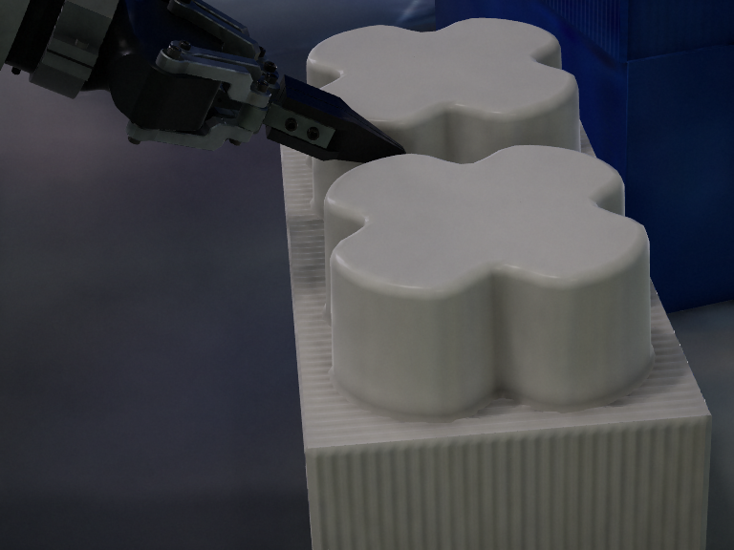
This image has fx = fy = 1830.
(1) Which is closer to the camera if you compare the surface at (287, 288) and the surface at (622, 538)?
Solution: surface at (622, 538)
(2) Give the depth of the surface at (313, 143) relative to the camera. In mm, please. Number only.
Solution: 751
(3) Distance of the surface at (420, 87) from camera < 2000 mm? True or false?
Solution: true
(4) how far away is the surface at (254, 489) from the camera in this shot
In mm, please. Number only.
Solution: 901
(5) Depth of the surface at (201, 36) from the viewer? In mm, please. Number only.
Solution: 749
